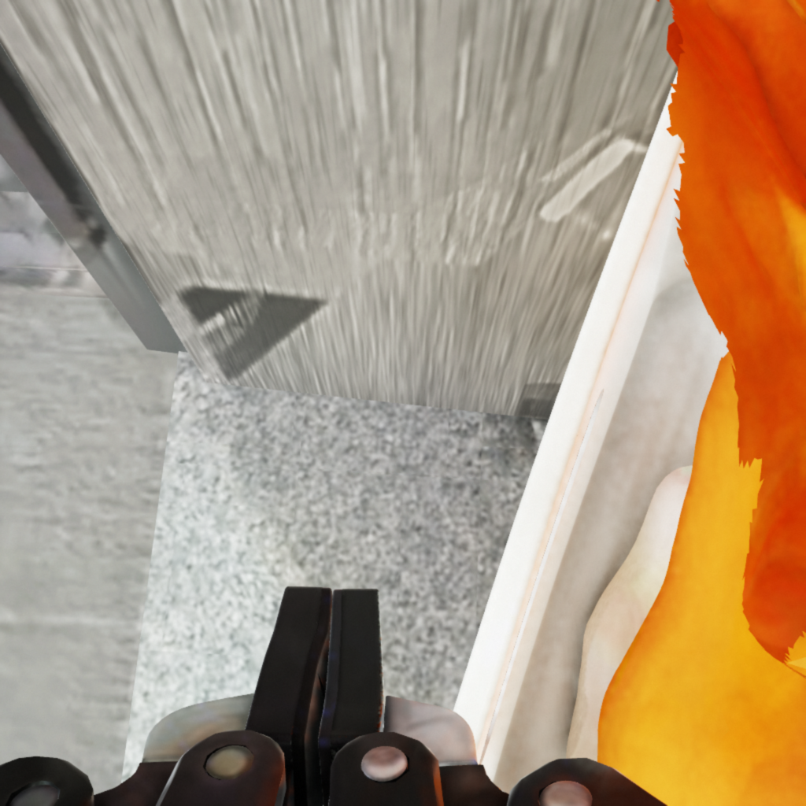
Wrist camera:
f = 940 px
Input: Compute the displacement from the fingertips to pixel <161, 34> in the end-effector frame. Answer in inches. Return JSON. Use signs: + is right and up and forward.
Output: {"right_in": -4.5, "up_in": 4.7, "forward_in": 15.5}
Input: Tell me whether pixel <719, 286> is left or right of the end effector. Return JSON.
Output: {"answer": "right"}
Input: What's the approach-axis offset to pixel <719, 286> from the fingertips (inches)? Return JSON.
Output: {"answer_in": 0.9}
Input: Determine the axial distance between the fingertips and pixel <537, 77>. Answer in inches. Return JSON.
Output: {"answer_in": 15.2}
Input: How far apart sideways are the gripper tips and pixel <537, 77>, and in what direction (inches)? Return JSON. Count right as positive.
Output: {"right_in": 3.2}
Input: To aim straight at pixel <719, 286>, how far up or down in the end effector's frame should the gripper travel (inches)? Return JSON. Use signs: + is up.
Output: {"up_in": 2.1}
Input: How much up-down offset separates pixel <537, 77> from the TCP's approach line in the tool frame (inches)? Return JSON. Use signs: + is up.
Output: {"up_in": 3.8}
